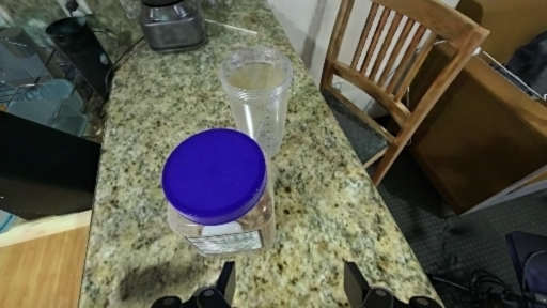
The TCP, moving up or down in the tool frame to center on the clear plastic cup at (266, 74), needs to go 20 cm up.
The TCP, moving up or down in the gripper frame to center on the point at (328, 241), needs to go 7 cm down.
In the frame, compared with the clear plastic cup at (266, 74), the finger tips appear lower.
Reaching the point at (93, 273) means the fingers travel 28 cm left, 11 cm down and 18 cm forward.
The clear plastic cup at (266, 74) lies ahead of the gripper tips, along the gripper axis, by 23 cm.
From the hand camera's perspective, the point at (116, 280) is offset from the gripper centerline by 11 cm down.
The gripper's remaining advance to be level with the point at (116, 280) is 17 cm.
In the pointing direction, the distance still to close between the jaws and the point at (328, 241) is 20 cm.
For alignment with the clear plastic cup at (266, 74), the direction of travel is left.
